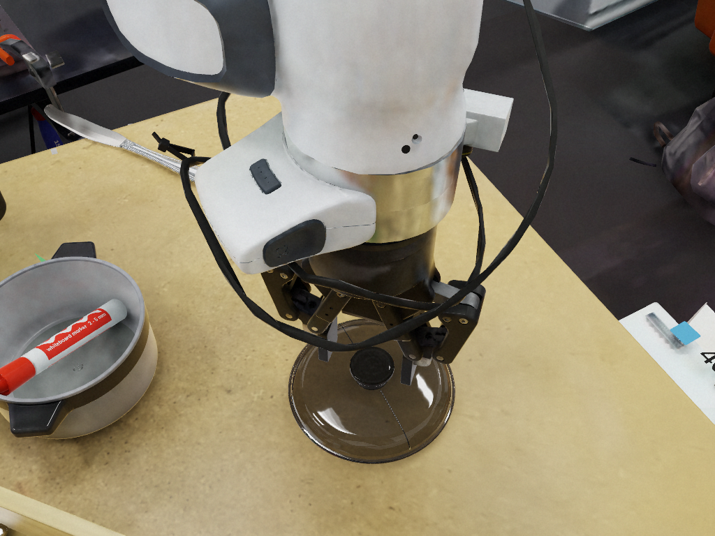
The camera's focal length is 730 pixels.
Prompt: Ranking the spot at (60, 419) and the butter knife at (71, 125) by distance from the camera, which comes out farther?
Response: The butter knife at (71, 125)

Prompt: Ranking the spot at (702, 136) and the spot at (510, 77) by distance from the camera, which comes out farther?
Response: The spot at (510, 77)

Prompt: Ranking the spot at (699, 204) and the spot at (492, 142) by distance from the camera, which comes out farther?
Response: The spot at (699, 204)

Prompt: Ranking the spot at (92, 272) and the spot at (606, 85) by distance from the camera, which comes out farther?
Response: The spot at (606, 85)

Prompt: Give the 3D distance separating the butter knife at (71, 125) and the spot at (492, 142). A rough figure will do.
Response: 50 cm

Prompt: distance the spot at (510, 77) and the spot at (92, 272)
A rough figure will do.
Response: 167 cm

